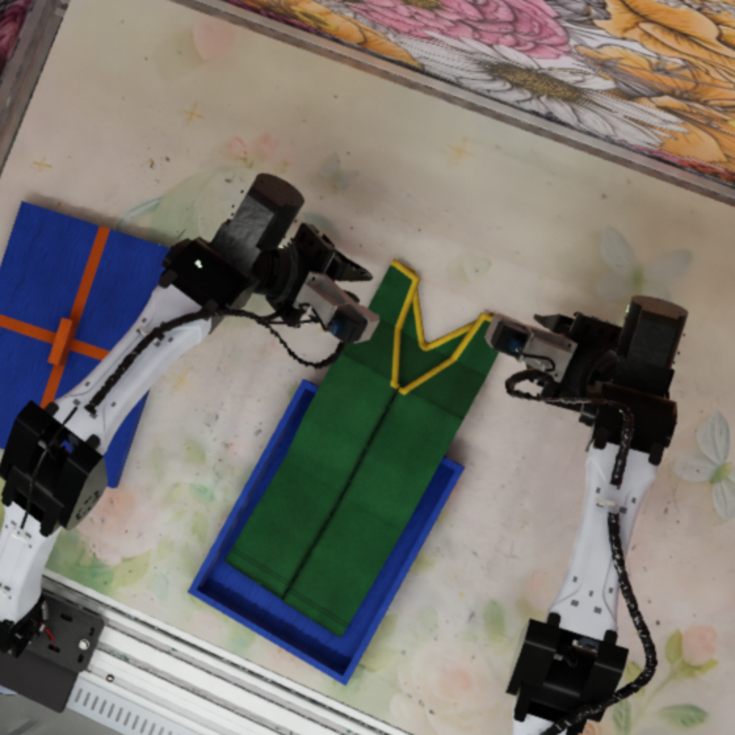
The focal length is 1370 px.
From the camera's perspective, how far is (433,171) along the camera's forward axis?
1633mm

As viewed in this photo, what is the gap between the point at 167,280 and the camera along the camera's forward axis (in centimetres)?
134.9

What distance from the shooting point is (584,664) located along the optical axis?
130.0cm

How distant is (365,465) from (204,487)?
0.670 ft

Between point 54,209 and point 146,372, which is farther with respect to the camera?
point 54,209

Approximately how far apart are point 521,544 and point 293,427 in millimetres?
299

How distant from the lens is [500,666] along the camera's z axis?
1602 millimetres

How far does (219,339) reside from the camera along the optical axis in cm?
165.0

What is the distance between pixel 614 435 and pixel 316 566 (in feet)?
1.51

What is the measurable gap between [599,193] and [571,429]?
0.910 feet

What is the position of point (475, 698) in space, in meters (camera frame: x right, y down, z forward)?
(0.124, 0.383, 1.604)

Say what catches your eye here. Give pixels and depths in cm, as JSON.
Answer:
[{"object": "sleeveless shirt", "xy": [386, 435], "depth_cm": 157.8}, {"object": "box", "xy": [214, 570], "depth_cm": 163.5}]

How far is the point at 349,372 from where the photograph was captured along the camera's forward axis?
1.59m

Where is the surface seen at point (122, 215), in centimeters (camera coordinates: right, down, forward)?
(-30.2, -18.7, 166.8)

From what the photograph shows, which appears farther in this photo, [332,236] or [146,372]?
[332,236]

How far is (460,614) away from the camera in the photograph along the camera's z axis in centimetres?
160.9

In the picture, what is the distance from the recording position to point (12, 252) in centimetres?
165.9
